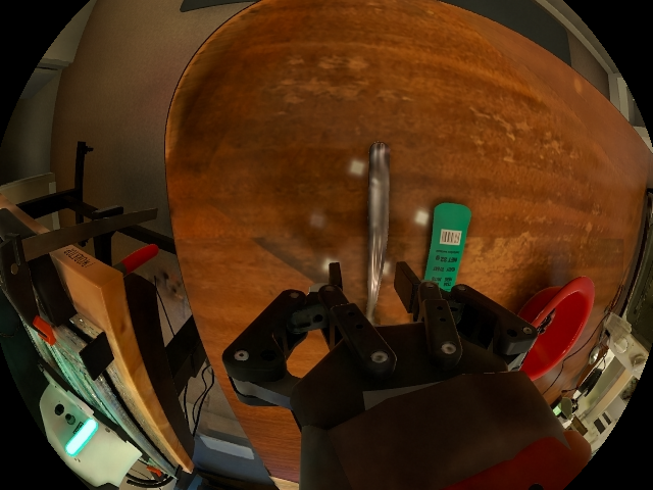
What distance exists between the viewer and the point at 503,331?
7.7cm

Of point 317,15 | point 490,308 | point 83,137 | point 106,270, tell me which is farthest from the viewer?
point 83,137

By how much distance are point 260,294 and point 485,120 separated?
23.6cm

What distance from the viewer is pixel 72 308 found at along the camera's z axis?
0.419 ft

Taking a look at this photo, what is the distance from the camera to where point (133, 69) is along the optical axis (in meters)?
0.681

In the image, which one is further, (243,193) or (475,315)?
(243,193)

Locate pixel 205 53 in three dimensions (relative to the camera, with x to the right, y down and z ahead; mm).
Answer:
(-95, -150, 124)

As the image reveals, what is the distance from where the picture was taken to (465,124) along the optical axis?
0.140 metres

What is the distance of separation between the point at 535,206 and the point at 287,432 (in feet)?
1.442

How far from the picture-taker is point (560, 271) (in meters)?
0.180

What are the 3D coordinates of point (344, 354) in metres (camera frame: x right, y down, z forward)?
(0.007, 0.040, 0.080)

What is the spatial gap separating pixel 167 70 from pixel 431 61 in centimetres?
122.5

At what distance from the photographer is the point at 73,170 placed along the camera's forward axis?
0.853 m

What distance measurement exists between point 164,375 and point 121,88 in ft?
4.673

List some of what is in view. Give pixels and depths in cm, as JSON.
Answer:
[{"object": "green packet", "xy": [442, 251], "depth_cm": 16.5}, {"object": "silver spoon", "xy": [379, 168], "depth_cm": 15.3}]

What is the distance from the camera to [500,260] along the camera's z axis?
0.581 ft

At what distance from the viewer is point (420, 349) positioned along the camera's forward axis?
0.079 metres

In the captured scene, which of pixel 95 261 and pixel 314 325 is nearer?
pixel 314 325
